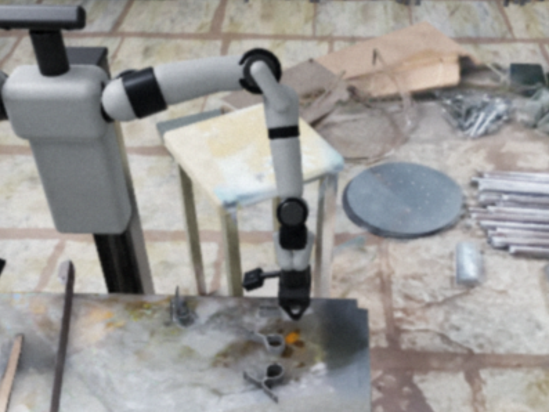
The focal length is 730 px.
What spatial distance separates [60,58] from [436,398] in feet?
5.24

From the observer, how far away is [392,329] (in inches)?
102.29

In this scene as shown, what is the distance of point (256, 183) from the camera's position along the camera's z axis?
2.07 metres

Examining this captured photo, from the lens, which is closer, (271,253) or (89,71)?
(89,71)

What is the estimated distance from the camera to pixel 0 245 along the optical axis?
303.6 cm

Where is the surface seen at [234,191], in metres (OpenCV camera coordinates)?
(-0.111, -0.040, 2.043)

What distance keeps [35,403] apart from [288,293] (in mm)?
552

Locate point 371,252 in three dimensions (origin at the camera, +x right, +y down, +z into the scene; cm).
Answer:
(39.1, 18.7, 292.0)

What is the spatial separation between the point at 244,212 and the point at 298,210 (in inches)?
67.57

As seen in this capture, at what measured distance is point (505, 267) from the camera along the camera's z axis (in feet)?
9.26

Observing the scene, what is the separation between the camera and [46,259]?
9.712 ft

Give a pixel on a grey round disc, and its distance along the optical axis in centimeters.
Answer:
(410, 206), 310.9 centimeters

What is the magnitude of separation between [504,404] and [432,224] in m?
0.89

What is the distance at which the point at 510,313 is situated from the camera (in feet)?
8.65

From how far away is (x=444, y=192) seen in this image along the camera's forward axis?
317.3cm

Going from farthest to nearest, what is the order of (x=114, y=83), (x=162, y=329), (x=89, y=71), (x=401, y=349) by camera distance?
(x=401, y=349), (x=162, y=329), (x=89, y=71), (x=114, y=83)

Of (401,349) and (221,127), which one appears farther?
(401,349)

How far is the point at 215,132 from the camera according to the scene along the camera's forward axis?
228.3 cm
